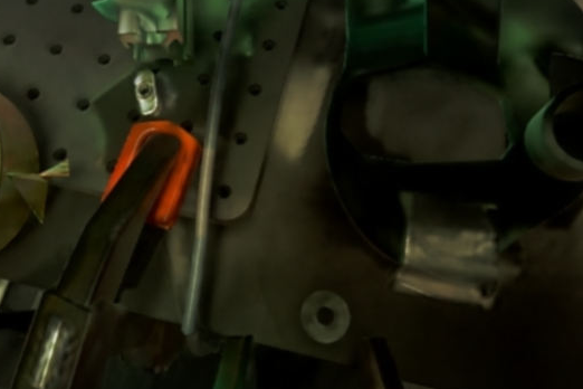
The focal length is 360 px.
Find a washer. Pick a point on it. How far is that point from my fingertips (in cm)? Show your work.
Where the fingertips would meet: at (306, 358), depth ≈ 10.5 cm
Washer: at (333, 333), depth ≈ 14.6 cm
Ahead = object depth − fingertip depth = 14.6 − 10.5 = 4.1 cm
Right of the fingertips ≈ 1.2 cm
Down from the fingertips ≈ 1.1 cm
Distance = √(ahead² + right² + down²) = √(4.1² + 1.2² + 1.1²) = 4.4 cm
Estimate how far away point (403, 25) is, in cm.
18.8
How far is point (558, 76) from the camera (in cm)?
16.9
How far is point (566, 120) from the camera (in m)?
0.170
